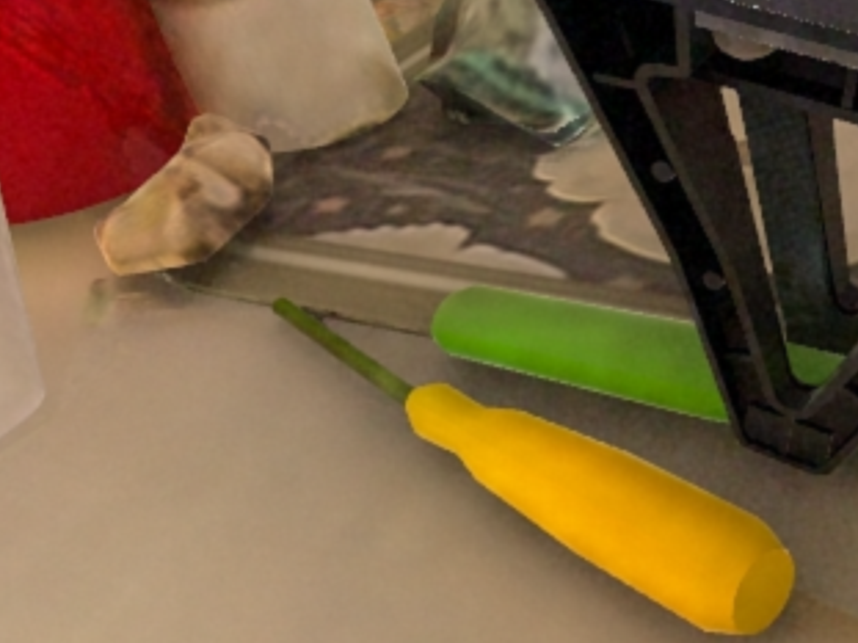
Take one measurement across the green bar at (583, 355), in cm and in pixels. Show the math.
Actual size ≈ 1.3 cm
Edges: (576, 385), (596, 306)
Size in pixels = √((596 − 576)² + (385 − 306)²) = 81 px
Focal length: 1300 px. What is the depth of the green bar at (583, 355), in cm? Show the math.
Depth = focal length × actual size ÷ size in pixels = 1300 × 1.3 ÷ 81 = 20.9 cm
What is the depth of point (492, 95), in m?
0.290
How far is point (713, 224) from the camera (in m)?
0.158
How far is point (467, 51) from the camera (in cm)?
29.5
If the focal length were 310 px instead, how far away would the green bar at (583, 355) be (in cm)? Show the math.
Depth = focal length × actual size ÷ size in pixels = 310 × 1.3 ÷ 81 = 5.0 cm
